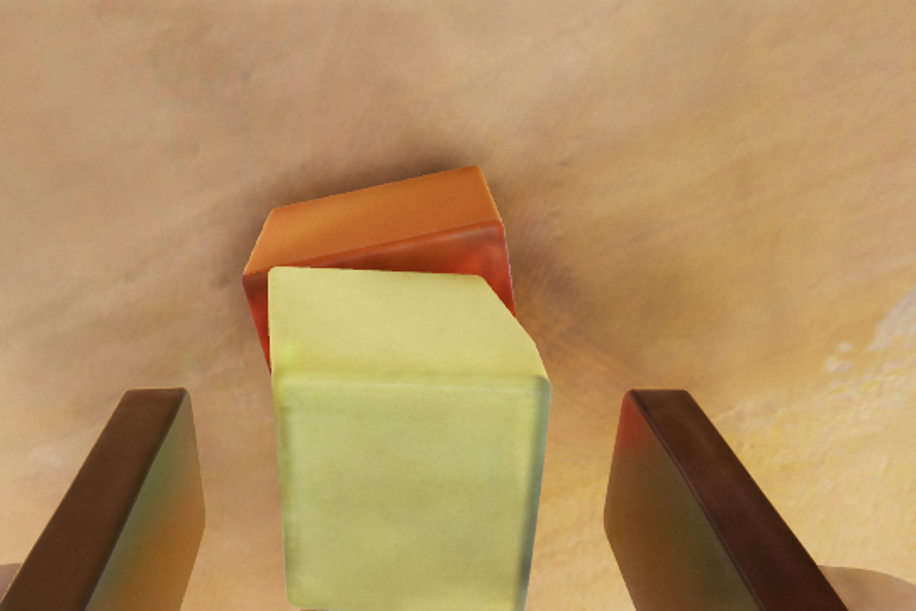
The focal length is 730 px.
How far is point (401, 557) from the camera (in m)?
0.08
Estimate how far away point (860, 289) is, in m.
0.13
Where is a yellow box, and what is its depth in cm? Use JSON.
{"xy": [406, 377], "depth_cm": 7.4}
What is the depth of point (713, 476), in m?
0.07
